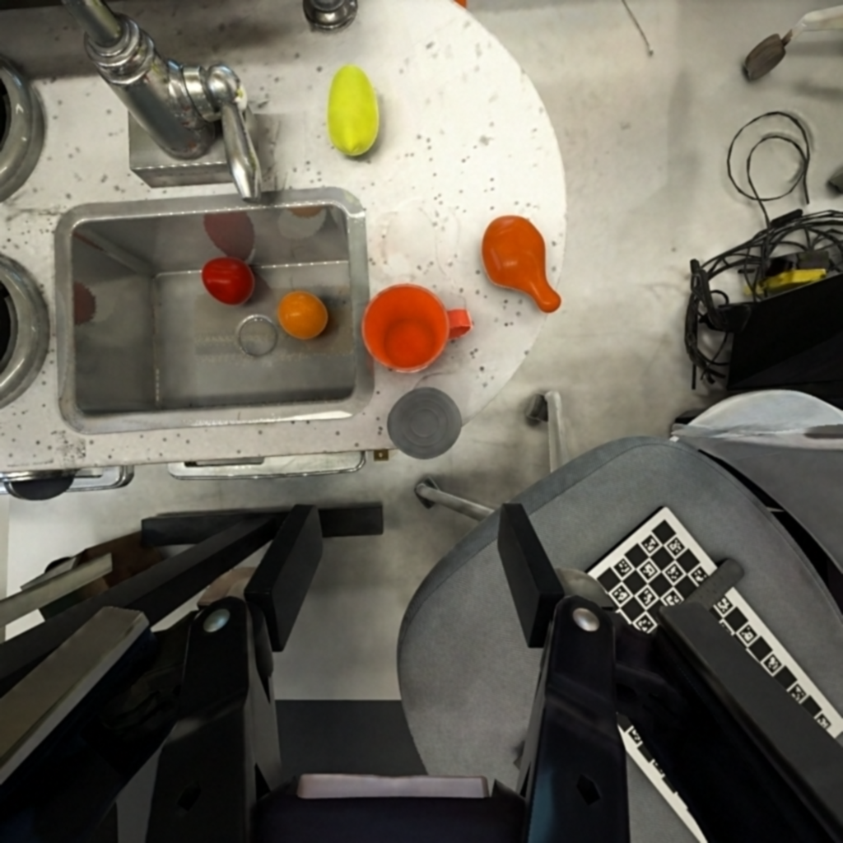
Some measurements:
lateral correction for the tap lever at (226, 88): 5 inches left
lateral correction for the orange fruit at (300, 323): 4 inches left
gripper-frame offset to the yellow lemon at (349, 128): 2 inches left, 7 inches up, 8 inches forward
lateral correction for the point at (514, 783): 4 inches right
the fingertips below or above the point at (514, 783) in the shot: above
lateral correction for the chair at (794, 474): 11 inches right
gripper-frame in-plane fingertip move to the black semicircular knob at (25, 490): 14 inches left, 4 inches down
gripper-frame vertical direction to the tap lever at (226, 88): up
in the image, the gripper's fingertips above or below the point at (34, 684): above
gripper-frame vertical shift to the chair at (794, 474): 2 inches down
